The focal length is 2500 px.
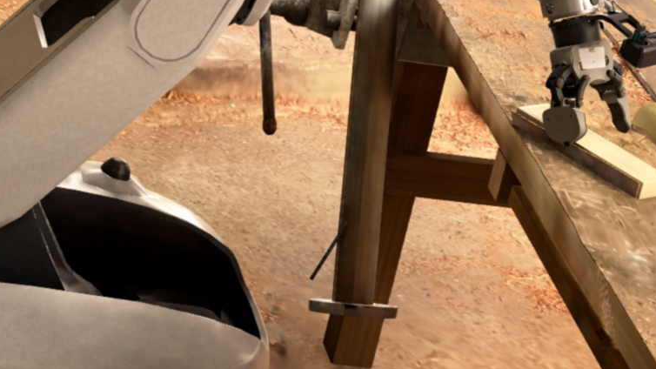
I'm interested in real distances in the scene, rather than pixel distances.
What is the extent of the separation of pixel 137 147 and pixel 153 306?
140.5cm

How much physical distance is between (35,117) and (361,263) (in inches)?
22.94

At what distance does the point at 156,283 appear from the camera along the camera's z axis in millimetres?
3567

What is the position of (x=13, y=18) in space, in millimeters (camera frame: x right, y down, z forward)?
(-416, -219, 3312)

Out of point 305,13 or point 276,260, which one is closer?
point 305,13

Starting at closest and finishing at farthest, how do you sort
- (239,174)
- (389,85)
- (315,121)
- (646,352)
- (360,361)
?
(646,352), (389,85), (360,361), (239,174), (315,121)

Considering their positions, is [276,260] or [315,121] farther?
[315,121]

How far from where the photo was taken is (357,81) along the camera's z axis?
11.550 feet

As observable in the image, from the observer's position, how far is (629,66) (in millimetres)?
3392

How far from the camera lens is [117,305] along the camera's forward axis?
10.603ft

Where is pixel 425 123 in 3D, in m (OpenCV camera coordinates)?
(0.150, -0.095, 3.857)

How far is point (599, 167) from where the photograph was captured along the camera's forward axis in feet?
9.778

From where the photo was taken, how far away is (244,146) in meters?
4.766

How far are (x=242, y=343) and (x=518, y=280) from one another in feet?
4.128

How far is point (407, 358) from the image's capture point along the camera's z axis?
13.445ft

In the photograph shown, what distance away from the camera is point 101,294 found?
11.492ft

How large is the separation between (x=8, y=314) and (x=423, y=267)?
139.6 cm

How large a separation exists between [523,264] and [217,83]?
766 millimetres

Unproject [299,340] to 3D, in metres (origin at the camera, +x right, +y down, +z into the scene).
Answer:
(-0.046, 0.254, 4.064)

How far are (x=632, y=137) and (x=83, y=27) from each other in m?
0.703

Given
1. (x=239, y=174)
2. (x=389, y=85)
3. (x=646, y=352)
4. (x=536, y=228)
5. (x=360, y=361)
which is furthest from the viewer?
(x=239, y=174)

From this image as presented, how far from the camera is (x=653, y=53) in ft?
9.572

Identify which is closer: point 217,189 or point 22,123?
point 22,123
